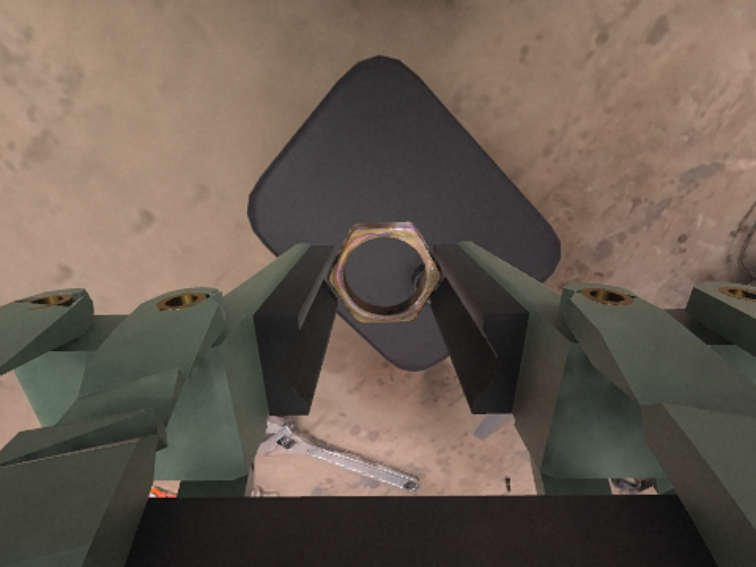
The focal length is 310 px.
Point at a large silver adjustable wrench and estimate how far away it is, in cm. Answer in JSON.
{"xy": [287, 440], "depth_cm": 57.0}
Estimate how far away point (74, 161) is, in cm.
42.7
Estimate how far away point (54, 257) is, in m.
0.475
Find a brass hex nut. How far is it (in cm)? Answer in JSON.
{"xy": [416, 241], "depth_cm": 9.1}
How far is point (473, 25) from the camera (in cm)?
36.9
